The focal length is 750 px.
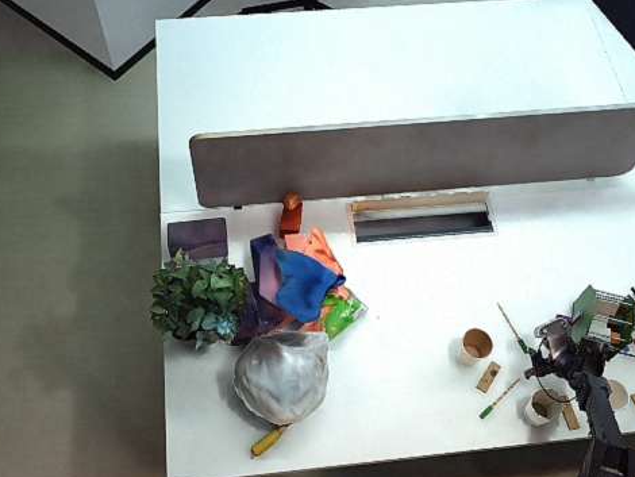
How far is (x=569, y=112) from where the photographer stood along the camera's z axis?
1.796 m

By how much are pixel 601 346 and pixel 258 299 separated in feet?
2.578

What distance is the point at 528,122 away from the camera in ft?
5.941

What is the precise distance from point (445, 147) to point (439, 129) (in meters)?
0.089

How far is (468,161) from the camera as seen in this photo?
76.24 inches

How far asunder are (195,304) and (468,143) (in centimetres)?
78.1

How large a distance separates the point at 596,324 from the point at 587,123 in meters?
0.493

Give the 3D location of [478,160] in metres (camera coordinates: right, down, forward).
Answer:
(0.419, -0.204, 1.937)

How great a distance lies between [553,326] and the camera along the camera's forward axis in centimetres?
168.8

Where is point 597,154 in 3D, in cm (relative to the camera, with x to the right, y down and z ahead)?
(74.4, -22.3, 198.8)

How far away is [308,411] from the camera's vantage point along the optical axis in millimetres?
1670

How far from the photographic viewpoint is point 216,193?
1.925 m

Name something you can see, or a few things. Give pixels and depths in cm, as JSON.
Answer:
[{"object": "potted plant", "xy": [199, 302], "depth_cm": 163.5}, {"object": "plain tan paper cup", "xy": [472, 339], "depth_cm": 182.7}, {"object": "white paper cup", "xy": [535, 410], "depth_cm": 178.8}, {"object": "desk mat", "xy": [632, 15], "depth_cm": 242.9}, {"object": "plastic bag", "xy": [264, 383], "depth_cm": 164.4}]

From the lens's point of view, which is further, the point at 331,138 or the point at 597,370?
the point at 331,138

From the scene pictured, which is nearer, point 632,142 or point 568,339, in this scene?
point 568,339

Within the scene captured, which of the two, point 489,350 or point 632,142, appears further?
point 632,142

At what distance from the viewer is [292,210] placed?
6.361 ft

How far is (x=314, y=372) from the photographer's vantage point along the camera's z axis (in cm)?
166.6
